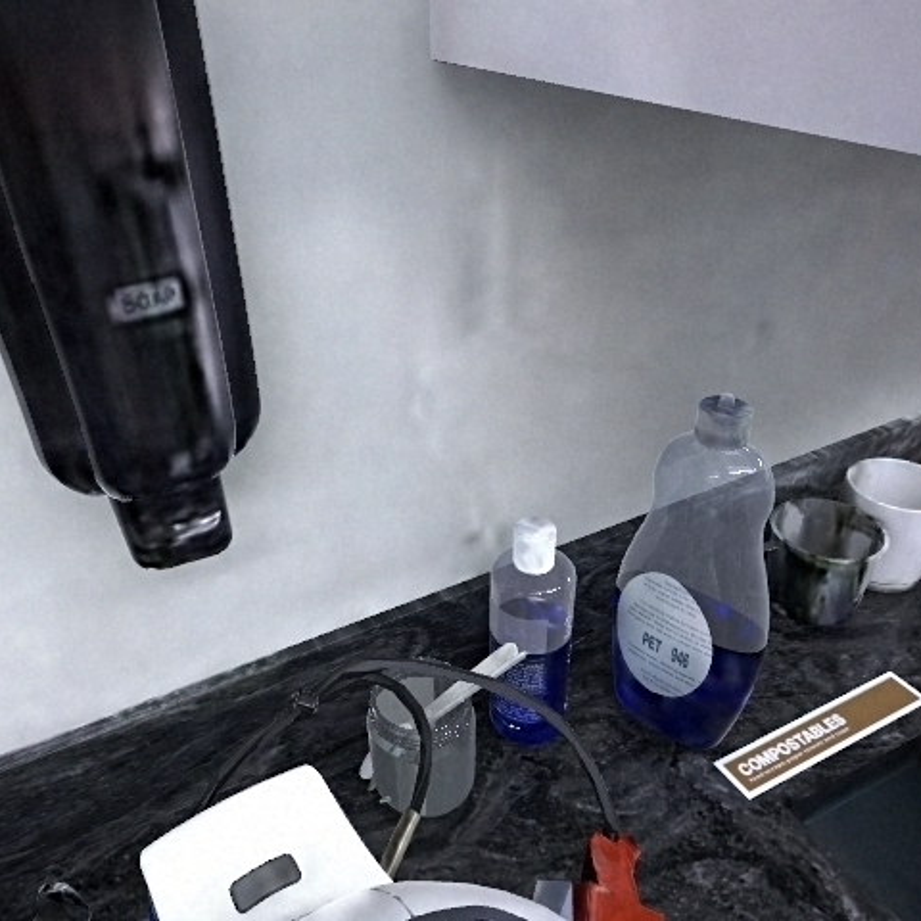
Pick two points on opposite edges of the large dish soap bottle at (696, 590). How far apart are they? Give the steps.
Actual size ≈ 9.9 cm
Endpoints: (617, 575), (769, 605)
Size in the image = √((769 − 617)² + (605 − 575)²) = 155 px
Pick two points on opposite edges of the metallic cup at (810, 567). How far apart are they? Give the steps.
Actual size ≈ 10.9 cm
Endpoints: (786, 616), (843, 503)
Size in the image = √((843 − 786)² + (616 − 503)²) = 127 px
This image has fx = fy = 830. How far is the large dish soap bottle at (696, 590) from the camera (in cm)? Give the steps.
Distance = focal length × actual size ÷ size in the image = 830 × 9.9 ÷ 155 = 53.0 cm
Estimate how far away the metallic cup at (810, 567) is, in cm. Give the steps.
Distance = focal length × actual size ÷ size in the image = 830 × 10.9 ÷ 127 = 71.2 cm
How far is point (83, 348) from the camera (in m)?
0.300
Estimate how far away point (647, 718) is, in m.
0.611
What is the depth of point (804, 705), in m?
0.626
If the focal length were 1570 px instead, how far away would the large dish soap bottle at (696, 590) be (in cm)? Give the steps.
Distance = focal length × actual size ÷ size in the image = 1570 × 9.9 ÷ 155 = 100.3 cm
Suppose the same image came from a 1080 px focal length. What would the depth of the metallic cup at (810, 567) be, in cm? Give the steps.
Distance = focal length × actual size ÷ size in the image = 1080 × 10.9 ÷ 127 = 92.7 cm
